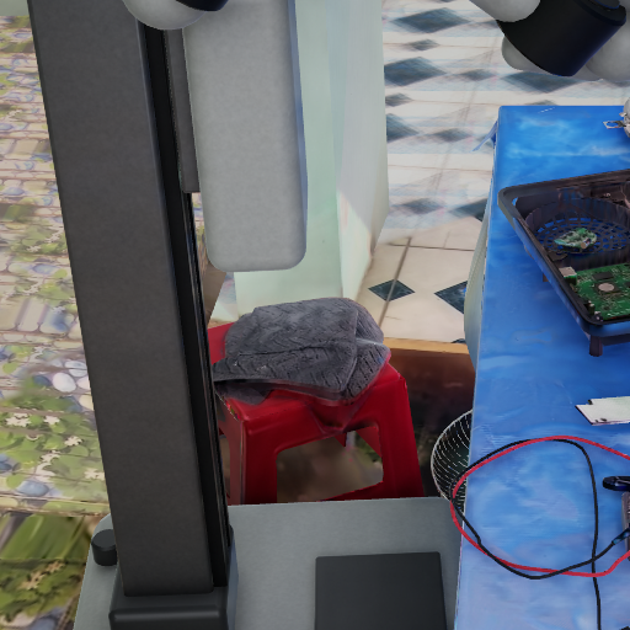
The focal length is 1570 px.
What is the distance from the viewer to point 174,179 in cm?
146.0

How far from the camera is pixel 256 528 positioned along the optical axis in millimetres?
1936

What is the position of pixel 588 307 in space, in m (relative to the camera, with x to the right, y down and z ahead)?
(0.262, -0.008, 1.499)

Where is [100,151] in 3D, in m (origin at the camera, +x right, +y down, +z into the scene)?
(-0.197, -0.149, 1.436)

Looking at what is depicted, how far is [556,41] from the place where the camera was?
3.887ft

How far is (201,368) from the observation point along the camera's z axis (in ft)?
5.149

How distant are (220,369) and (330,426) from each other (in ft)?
0.546

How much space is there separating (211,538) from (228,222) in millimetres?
409

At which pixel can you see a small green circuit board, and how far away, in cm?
(577, 239), 162.8 cm

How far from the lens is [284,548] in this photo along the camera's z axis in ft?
6.233

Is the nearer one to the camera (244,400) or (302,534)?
(302,534)

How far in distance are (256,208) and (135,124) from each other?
0.436ft

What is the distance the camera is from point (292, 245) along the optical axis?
144.9 centimetres

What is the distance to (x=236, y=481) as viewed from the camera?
6.876ft

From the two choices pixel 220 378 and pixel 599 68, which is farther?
pixel 220 378

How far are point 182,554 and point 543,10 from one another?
0.767 meters

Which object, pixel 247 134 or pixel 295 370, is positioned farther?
pixel 295 370

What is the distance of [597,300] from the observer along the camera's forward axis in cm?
151.7

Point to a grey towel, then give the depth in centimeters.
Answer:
(302,366), 206.5 centimeters
